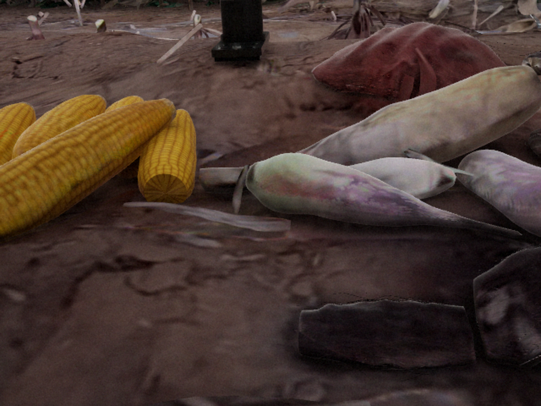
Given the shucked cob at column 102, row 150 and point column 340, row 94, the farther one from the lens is point column 340, row 94.
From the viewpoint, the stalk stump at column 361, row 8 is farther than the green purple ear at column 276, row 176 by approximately 0.483 m.
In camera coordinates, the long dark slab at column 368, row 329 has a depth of 0.225 m.
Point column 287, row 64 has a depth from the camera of 0.655 m.
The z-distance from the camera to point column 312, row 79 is 0.584 m.
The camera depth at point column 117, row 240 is 0.324 m.
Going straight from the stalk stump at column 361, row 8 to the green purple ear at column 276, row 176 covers 0.595 m.
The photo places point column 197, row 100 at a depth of 0.591 m.
